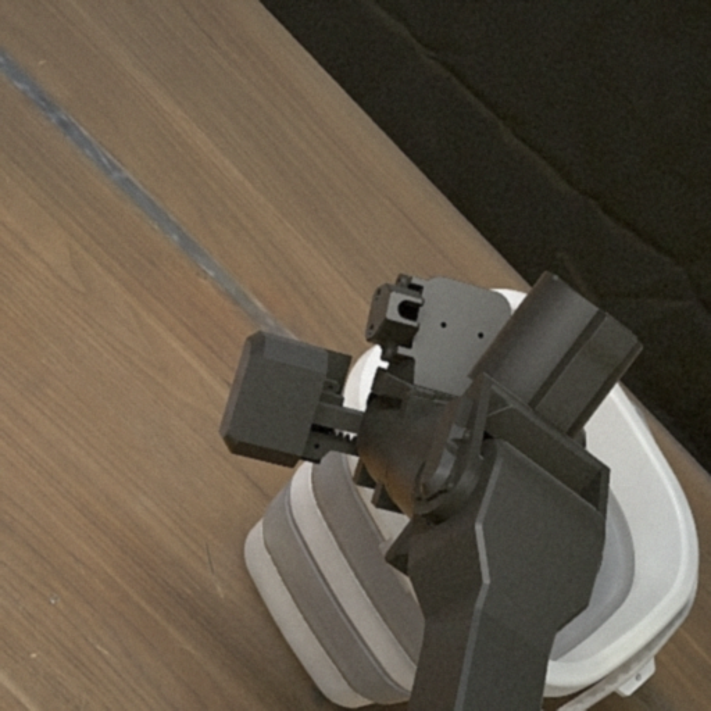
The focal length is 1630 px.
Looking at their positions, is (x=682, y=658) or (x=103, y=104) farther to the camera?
(x=682, y=658)

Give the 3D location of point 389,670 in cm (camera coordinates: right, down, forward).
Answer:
(2.1, 19.4, 100.3)

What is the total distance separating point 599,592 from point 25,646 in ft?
1.222

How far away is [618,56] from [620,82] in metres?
0.023

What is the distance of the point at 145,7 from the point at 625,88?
0.384 metres

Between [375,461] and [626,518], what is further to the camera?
[626,518]

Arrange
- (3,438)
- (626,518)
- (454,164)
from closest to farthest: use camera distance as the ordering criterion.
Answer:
(3,438) → (626,518) → (454,164)

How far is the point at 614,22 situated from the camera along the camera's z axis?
126.1 centimetres

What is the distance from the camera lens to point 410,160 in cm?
139.3

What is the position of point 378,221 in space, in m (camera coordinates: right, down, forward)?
(0.019, -0.109, 1.330)

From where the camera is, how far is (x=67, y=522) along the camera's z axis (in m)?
1.015

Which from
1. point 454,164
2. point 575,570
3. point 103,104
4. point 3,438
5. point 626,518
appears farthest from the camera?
point 454,164

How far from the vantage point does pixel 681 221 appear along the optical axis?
4.418 ft

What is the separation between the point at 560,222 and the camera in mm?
1387

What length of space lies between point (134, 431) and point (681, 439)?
0.592 m

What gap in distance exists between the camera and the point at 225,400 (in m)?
1.141

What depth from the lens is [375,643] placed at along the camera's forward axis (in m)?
1.001

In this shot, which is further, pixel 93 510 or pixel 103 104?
pixel 103 104

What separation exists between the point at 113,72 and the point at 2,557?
0.415 metres

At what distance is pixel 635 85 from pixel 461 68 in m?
0.144

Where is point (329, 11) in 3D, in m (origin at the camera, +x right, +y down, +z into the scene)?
(-0.021, -0.285, 1.352)

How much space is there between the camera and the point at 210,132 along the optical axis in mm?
1257

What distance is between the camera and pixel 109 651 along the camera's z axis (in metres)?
0.991
